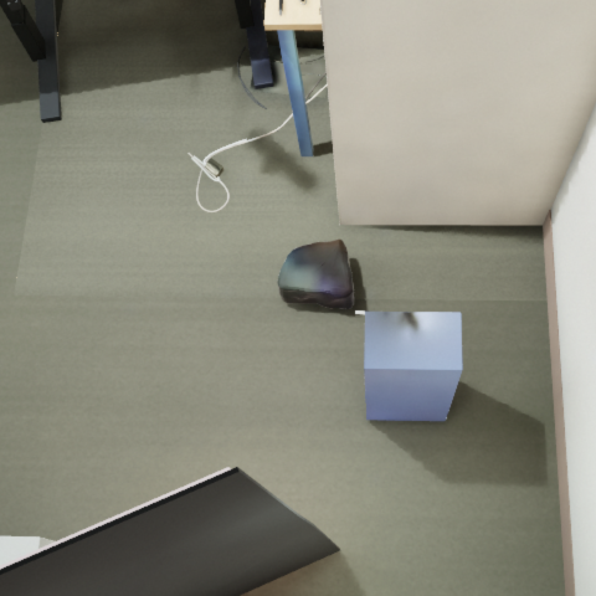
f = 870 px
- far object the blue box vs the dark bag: dark bag
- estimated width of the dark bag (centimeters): 23
